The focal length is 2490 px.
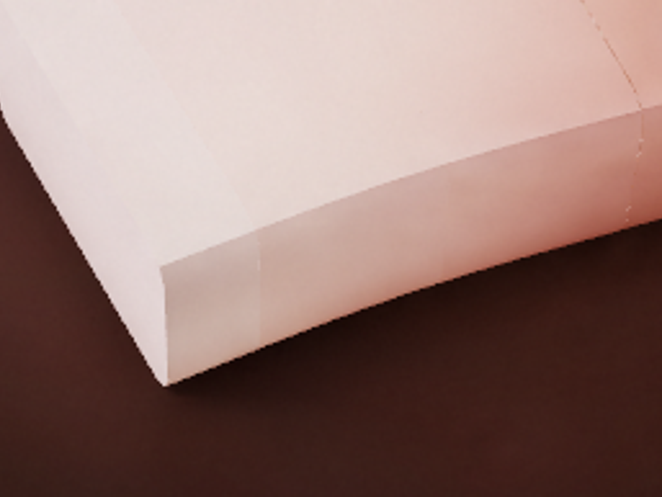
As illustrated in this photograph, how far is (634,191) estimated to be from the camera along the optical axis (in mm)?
232

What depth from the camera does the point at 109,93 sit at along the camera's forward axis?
0.223m

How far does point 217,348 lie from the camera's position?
223 mm

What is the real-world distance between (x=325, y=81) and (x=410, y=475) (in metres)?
0.036

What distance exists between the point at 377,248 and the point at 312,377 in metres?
0.014

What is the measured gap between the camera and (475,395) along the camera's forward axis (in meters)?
0.226

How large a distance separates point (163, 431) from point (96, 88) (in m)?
0.031

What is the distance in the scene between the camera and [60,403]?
22.4 centimetres

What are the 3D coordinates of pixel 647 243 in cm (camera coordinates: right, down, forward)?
(3.0, 0.0, 23.8)

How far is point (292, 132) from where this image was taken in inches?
8.68

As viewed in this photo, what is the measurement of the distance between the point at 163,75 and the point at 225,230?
0.018m

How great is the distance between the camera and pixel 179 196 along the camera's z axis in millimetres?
215

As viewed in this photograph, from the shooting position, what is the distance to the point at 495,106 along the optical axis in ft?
0.732

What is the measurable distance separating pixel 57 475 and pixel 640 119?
2.40 inches

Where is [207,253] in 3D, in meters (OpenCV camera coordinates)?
(-0.011, 0.000, 0.213)

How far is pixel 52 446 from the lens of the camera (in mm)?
221

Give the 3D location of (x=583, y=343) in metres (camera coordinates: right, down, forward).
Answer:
(0.023, 0.009, 0.230)
